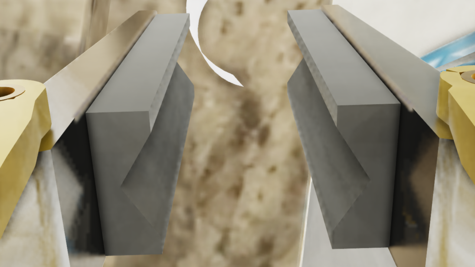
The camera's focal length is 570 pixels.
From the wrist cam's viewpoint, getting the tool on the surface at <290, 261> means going down.
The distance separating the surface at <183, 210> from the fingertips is 8 centimetres.
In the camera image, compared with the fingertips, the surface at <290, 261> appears lower.
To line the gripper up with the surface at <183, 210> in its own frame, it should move 2 centimetres left and 7 centimetres down.
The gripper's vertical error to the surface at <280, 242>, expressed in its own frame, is 8 centimetres down.
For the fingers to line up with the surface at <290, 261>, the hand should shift 2 centimetres right.
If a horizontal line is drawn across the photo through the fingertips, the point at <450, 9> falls above it.
